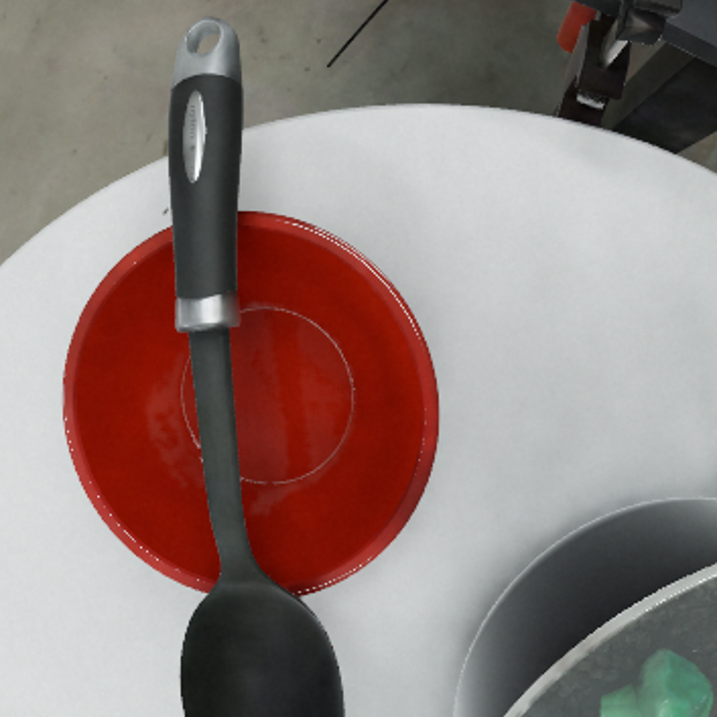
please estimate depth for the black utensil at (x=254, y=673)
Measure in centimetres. 24.7 centimeters
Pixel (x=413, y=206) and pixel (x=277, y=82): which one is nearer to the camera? pixel (x=413, y=206)
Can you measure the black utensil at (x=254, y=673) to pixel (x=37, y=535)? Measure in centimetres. 16.2 centimeters
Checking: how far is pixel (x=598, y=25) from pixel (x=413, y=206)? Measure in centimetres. 12.6 centimeters
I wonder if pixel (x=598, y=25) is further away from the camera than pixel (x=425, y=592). no
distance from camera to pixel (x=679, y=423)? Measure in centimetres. 28.0 centimeters
